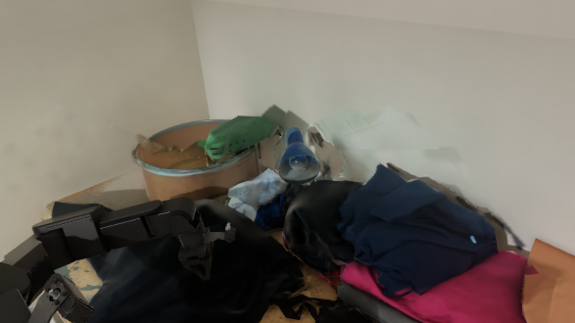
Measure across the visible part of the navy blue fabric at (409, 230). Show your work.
Actual size ≈ 25.3 cm
Edge pixels: (368, 265), (449, 198)
Apparent size = √((449 - 368)² + (265 - 198)²) = 105 px
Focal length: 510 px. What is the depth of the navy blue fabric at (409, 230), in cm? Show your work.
Distance from the camera = focal length · actual size / apparent size = 510 · 25.3 / 105 = 122.9 cm
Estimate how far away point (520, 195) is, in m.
1.158
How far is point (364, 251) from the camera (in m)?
1.234
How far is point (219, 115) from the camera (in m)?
2.201
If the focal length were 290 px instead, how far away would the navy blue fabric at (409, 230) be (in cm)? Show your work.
Distance from the camera = focal length · actual size / apparent size = 290 · 25.3 / 105 = 69.9 cm
